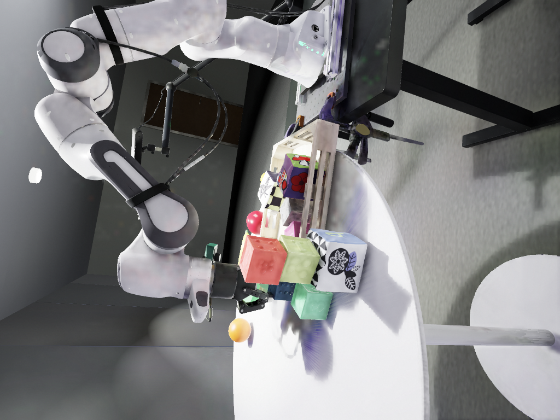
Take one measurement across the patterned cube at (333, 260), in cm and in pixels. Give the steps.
Actual size ≈ 9.8 cm
Opposite edges: (329, 291), (338, 231)
Size in pixels = √((338 − 329)² + (291 − 231)²) = 61 px
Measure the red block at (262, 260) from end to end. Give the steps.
Actual size ≈ 7.5 cm
Opposite edges: (259, 283), (266, 237)
Size in pixels = √((266 − 259)² + (283 − 237)²) = 47 px
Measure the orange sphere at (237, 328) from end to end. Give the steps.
Actual size ≈ 7.1 cm
Opposite edges: (231, 322), (247, 338)
Size in pixels = √((247 − 231)² + (338 − 322)²) = 23 px
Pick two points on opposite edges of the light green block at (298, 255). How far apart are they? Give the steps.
Actual size ≈ 7.3 cm
Opposite edges: (296, 283), (300, 237)
Size in pixels = √((300 − 296)² + (283 − 237)²) = 46 px
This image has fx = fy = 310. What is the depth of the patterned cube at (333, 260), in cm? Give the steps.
Distance from the camera = focal length × actual size ÷ size in pixels = 310 × 9.8 ÷ 61 = 49.8 cm
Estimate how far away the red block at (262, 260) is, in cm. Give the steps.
Distance from the camera = focal length × actual size ÷ size in pixels = 310 × 7.5 ÷ 47 = 49.5 cm
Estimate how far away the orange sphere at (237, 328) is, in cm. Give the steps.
Distance from the camera = focal length × actual size ÷ size in pixels = 310 × 7.1 ÷ 23 = 95.7 cm
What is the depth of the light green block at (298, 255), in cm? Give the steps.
Distance from the camera = focal length × actual size ÷ size in pixels = 310 × 7.3 ÷ 46 = 49.2 cm
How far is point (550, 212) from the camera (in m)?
1.201
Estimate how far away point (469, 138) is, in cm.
152.2
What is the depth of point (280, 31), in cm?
83.3
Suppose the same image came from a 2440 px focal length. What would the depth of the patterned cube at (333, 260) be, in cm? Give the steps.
Distance from the camera = focal length × actual size ÷ size in pixels = 2440 × 9.8 ÷ 61 = 392.0 cm
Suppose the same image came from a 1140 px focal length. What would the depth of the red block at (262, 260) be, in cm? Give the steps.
Distance from the camera = focal length × actual size ÷ size in pixels = 1140 × 7.5 ÷ 47 = 181.9 cm
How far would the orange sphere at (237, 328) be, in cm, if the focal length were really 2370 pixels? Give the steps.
Distance from the camera = focal length × actual size ÷ size in pixels = 2370 × 7.1 ÷ 23 = 731.6 cm
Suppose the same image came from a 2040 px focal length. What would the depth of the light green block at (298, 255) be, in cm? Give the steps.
Distance from the camera = focal length × actual size ÷ size in pixels = 2040 × 7.3 ÷ 46 = 323.7 cm
